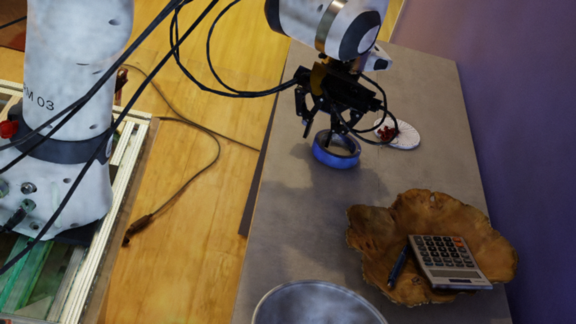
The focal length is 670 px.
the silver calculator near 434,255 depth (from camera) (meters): 1.1
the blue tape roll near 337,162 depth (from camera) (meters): 1.3
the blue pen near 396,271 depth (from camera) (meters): 1.1
